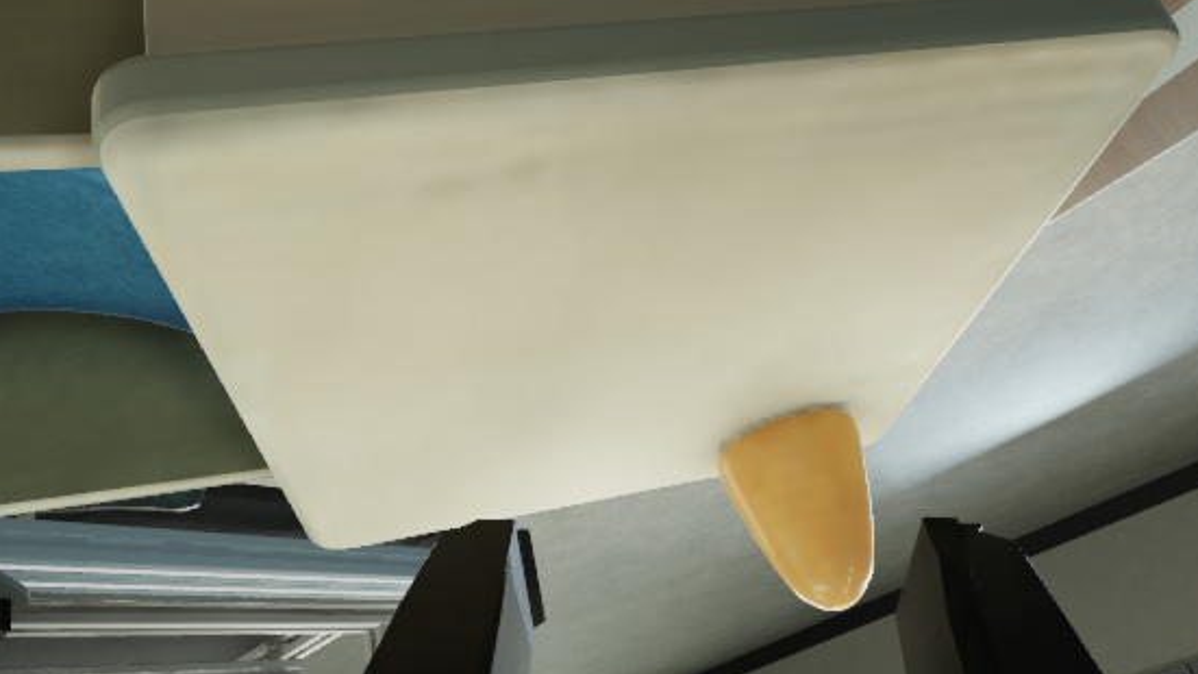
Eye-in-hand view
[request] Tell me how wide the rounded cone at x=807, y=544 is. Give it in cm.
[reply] 3.0 cm
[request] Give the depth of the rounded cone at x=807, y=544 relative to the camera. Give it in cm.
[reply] 21.8 cm
